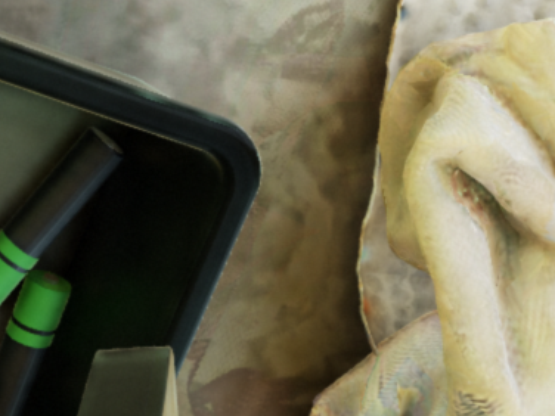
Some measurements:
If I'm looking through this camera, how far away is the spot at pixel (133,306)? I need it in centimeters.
The camera is 36.0cm from the spot at pixel (133,306).

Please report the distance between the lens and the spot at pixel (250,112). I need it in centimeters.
Depth: 39.0cm.

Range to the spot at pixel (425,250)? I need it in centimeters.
Roughly 34.9cm.

